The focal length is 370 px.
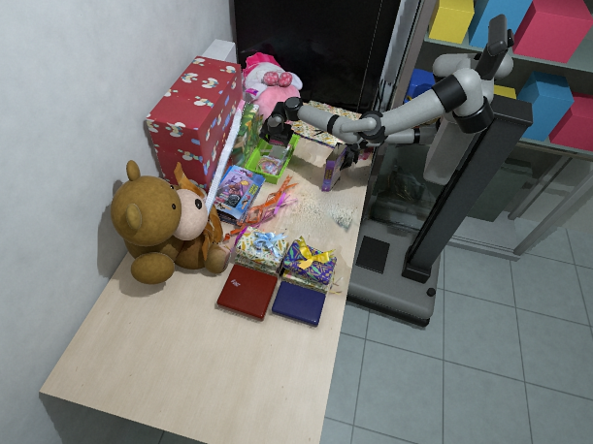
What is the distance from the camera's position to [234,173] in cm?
136.7

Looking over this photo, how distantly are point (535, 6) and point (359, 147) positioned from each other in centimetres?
80.0

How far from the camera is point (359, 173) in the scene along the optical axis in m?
1.52

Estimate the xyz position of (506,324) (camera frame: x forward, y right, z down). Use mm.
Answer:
(2019, 1139, 554)

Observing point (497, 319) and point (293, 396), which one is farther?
point (497, 319)

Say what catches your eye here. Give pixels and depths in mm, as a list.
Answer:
- long white strip [232,141]: 1323 mm
- purple gift [313,269]: 1145 mm
- dark blue box [297,305]: 1128 mm
- dark red box [244,283]: 1154 mm
- brown animal plush [181,227]: 1037 mm

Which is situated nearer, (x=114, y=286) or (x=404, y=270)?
(x=114, y=286)

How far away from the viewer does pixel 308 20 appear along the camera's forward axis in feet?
4.83

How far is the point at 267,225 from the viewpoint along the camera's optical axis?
133.7 centimetres

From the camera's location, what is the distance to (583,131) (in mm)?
1583

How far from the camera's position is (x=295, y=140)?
1.55m

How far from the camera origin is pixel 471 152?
1.26 metres

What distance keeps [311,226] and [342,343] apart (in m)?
0.85

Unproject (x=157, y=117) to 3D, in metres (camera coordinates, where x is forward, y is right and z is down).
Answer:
(1.119, -0.421, -0.318)

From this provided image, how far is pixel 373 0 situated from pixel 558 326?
193.2cm

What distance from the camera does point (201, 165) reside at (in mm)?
1221

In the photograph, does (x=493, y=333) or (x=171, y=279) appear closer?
(x=171, y=279)

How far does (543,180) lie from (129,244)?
2172 mm
